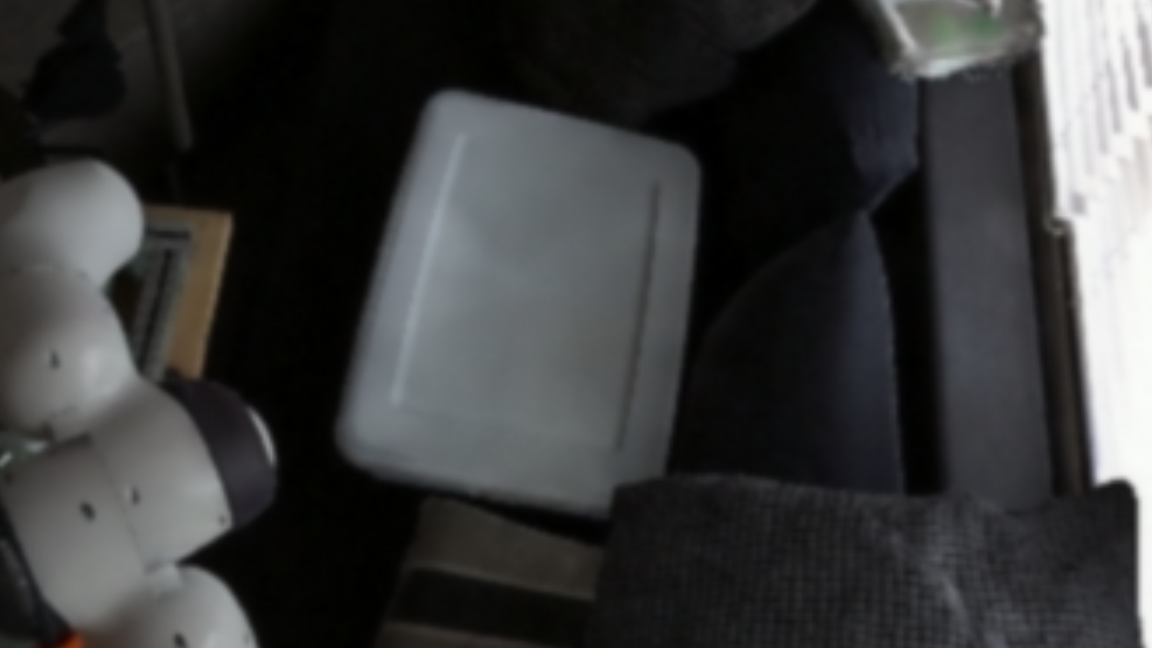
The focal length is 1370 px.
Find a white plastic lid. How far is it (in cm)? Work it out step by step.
Location: (540, 338)
Endpoints: (371, 272), (685, 342)
Apparent size = sqrt((685 - 371)^2 + (342 - 272)^2) = 322 px
Actual size ≈ 42.5 cm
Depth = focal length * actual size / apparent size = 1370 * 42.5 / 322 = 180.8 cm
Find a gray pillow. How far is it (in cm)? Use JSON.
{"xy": [607, 1], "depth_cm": 198.8}
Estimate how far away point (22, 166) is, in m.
2.323
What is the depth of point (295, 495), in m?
1.767
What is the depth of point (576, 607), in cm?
154.2
